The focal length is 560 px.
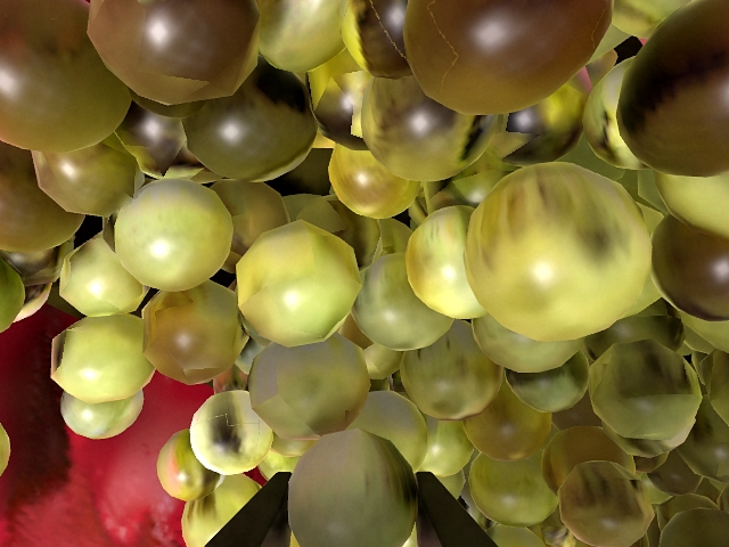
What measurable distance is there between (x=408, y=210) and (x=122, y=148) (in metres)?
0.089

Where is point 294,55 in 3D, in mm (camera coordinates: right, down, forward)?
(-15, -47, 121)

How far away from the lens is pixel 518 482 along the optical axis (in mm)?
207

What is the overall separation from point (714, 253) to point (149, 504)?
0.193 metres

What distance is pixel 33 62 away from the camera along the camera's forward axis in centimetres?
10.0

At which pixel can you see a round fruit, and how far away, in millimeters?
(344, 483), 121 millimeters

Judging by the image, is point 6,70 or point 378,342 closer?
point 6,70

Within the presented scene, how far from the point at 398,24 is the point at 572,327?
0.063 meters

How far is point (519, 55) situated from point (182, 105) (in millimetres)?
74

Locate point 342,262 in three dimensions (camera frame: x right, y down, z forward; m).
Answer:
(-0.005, -0.003, 0.136)

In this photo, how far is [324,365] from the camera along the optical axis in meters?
0.151

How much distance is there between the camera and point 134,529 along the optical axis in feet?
0.635

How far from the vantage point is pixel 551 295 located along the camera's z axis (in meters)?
0.096

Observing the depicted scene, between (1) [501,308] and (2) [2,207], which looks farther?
(2) [2,207]

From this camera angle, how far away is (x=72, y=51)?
103 mm

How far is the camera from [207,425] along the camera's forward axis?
18.4cm

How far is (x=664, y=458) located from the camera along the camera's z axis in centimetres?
22.5

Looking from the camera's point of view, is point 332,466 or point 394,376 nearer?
point 332,466
